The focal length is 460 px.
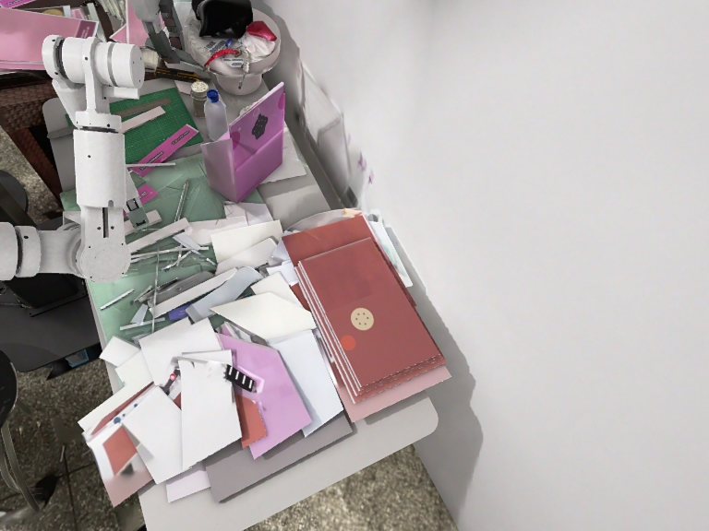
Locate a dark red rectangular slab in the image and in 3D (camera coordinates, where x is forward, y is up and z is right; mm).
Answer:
(375, 335), at (1018, -154, 46)

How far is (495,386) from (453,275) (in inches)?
10.66

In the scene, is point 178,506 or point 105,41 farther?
point 105,41

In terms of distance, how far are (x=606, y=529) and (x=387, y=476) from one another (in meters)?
0.919

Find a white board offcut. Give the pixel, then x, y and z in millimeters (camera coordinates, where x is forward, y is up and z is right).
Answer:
[282, 321], at (1026, -124, -159)

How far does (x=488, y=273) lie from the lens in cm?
90.2

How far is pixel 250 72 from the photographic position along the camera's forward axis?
125.8 cm

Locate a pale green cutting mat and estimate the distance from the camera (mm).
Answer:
(200, 206), 1187 mm

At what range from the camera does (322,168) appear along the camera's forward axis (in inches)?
59.42

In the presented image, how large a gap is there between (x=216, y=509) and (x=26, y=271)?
0.546m

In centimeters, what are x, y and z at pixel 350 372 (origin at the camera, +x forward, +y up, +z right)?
(98.0, -22.9, -0.9)

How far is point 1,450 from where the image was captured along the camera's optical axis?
133.2cm

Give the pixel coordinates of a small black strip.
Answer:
[238,380]

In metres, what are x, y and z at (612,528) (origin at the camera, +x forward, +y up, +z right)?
(0.850, -0.486, 0.476)

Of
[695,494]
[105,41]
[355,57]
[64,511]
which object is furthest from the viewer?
[64,511]

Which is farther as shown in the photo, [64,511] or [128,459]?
[64,511]

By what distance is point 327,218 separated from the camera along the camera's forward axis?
1.200m

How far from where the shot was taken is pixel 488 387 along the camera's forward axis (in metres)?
1.066

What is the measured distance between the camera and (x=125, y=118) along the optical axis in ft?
4.213

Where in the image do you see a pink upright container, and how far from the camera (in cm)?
(240,161), 108.0 cm

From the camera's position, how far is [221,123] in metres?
1.238

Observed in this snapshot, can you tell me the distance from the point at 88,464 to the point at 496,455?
132.7 centimetres
